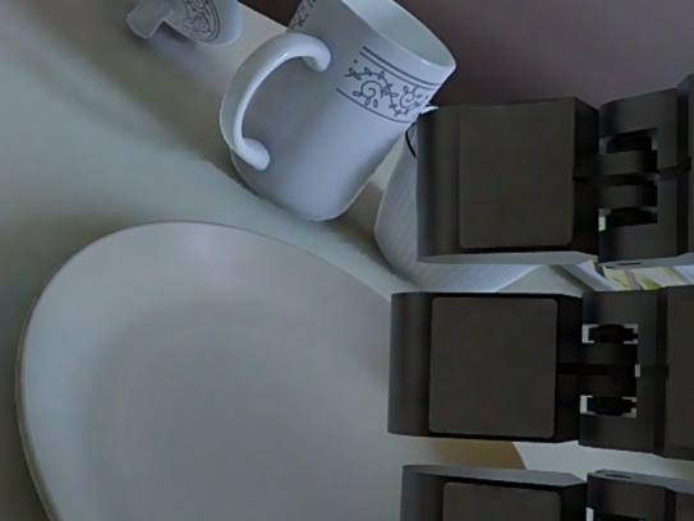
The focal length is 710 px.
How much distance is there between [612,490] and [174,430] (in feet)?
0.443

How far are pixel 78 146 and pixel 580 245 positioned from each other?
0.809 feet

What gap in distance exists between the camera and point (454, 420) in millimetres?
135

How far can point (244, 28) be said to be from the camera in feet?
1.852

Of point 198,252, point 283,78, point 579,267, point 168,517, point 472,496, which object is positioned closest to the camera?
point 472,496

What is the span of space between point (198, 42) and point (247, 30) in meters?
0.085

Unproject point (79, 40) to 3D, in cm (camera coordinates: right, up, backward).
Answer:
(-14.6, 11.9, -39.4)

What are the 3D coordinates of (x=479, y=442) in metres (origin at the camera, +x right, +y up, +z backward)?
(0.054, -0.074, -0.289)

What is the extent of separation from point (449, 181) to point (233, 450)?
0.426ft

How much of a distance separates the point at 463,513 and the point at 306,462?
0.121 m

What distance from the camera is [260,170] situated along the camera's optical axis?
37.0 centimetres

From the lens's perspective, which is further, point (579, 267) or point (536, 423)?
point (579, 267)

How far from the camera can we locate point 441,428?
135mm

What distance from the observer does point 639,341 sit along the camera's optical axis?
140mm

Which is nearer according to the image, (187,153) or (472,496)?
(472,496)

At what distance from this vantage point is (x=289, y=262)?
0.984ft

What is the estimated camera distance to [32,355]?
18.3 centimetres

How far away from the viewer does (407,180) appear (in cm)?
38.8

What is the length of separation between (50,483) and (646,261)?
138mm

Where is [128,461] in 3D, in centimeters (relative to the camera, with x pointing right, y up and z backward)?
(-6.4, -5.9, -19.9)

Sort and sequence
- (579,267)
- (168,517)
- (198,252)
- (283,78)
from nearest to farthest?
1. (168,517)
2. (198,252)
3. (283,78)
4. (579,267)

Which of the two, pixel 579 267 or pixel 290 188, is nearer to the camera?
pixel 290 188

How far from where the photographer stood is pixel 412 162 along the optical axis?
1.251 feet
